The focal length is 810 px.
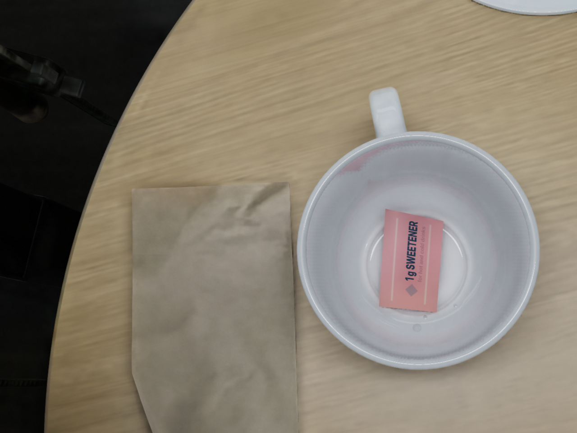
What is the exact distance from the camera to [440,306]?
472mm

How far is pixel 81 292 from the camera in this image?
51.8 cm

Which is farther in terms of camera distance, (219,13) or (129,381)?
(219,13)

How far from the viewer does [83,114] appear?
1333 mm

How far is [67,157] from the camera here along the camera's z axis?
4.343 ft

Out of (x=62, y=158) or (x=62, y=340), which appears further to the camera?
(x=62, y=158)

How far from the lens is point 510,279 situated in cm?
43.9

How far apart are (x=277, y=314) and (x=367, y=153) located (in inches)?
5.12

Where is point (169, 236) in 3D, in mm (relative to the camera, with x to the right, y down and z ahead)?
(-75, 12, 509)

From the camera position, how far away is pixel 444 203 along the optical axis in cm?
47.6

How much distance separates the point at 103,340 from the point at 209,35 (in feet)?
0.69

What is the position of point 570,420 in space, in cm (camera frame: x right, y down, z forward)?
(16.0, 11.6, 45.8)

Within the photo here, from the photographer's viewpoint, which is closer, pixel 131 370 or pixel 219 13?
pixel 131 370

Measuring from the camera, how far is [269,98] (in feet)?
1.71

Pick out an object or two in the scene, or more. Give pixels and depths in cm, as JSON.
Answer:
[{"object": "pink packet", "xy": [418, 233], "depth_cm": 47.5}, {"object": "brown napkin", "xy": [208, 353], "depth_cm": 49.6}]

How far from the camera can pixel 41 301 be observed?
50.71 inches

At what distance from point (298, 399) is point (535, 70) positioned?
0.25 meters

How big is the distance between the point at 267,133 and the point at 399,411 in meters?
0.19
